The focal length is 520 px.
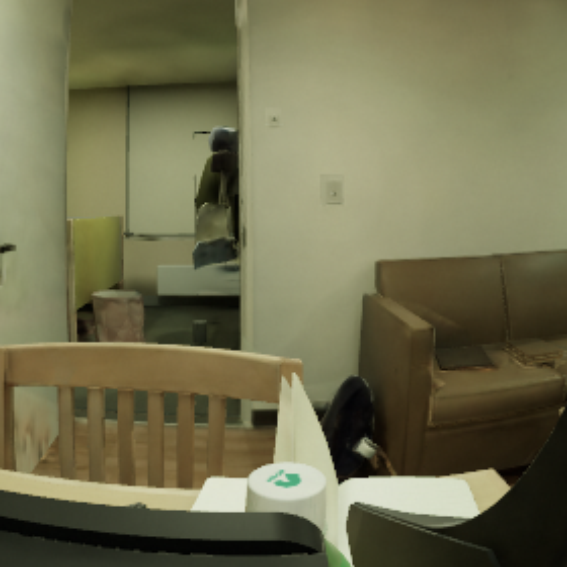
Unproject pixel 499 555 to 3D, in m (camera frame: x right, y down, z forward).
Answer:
(0.032, 0.040, 0.065)

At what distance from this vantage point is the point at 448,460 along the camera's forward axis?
1848 millimetres

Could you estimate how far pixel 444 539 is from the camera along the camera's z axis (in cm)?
8.2

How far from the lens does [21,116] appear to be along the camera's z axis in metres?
1.718

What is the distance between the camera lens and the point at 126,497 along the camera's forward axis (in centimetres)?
51.8

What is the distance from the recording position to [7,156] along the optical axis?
5.296 feet

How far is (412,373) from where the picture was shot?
1787 millimetres

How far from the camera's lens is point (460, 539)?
0.078 metres

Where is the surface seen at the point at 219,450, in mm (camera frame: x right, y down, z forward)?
(-86, 245, 733)

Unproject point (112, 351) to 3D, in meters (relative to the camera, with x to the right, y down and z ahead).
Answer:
(-0.247, 0.105, 0.734)

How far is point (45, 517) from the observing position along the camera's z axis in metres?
0.036

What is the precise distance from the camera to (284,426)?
0.416m
